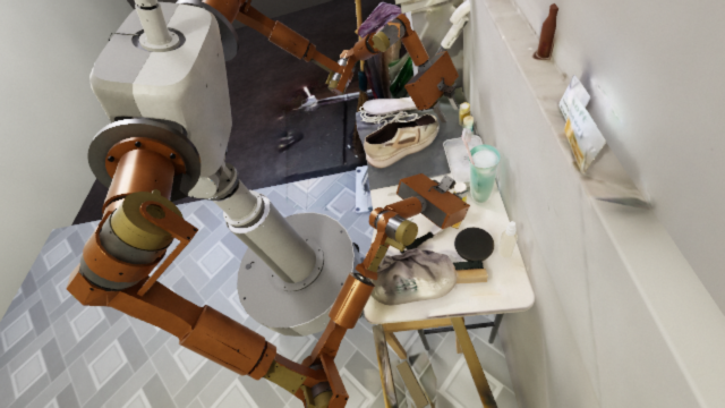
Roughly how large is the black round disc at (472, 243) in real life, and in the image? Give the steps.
Actual size ≈ 9.8 cm
Edge pixels: (454, 245), (493, 242)
Size in the image = √((493 − 454)² + (245 − 242)²) = 39 px
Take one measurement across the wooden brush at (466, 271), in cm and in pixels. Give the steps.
Actual size ≈ 6.8 cm
Edge pixels: (456, 273), (485, 270)
Size in the image = √((485 − 456)² + (273 − 270)²) = 29 px
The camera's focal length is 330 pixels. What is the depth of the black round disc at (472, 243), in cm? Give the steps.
Distance from the camera = focal length × actual size ÷ size in the image = 330 × 9.8 ÷ 39 = 82.9 cm
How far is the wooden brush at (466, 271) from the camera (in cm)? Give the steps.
Distance from the camera = focal length × actual size ÷ size in the image = 330 × 6.8 ÷ 29 = 77.4 cm
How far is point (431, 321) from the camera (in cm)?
103.7
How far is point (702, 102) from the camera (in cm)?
32.9
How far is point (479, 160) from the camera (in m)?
0.833
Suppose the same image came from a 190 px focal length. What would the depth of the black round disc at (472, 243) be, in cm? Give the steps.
Distance from the camera = focal length × actual size ÷ size in the image = 190 × 9.8 ÷ 39 = 47.7 cm
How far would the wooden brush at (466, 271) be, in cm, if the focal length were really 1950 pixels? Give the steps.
Distance from the camera = focal length × actual size ÷ size in the image = 1950 × 6.8 ÷ 29 = 457.2 cm
